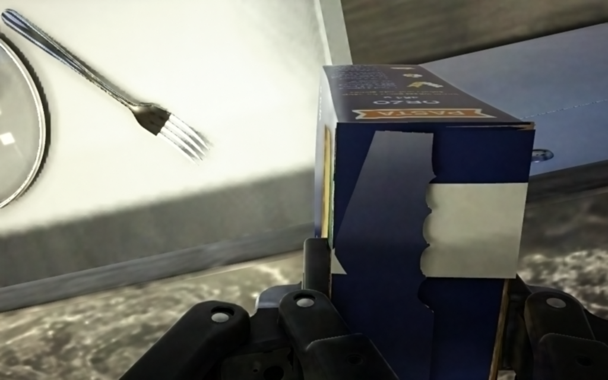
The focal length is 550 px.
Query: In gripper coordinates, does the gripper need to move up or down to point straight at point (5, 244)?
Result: Down.
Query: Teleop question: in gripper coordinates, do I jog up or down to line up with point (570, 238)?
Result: Down.
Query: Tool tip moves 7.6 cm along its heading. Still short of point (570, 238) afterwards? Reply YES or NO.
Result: YES.
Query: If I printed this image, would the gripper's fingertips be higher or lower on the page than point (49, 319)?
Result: Higher.
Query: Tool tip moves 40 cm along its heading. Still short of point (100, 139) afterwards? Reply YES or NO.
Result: NO.
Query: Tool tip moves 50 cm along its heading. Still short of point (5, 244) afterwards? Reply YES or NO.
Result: NO.
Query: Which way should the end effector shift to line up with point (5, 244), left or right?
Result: Left.
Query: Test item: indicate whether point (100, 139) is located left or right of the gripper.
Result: Left.
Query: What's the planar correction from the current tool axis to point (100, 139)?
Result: 18.9 cm to the left, 2.2 cm down.
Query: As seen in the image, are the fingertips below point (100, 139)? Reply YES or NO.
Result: YES.
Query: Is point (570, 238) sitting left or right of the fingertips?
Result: Right.
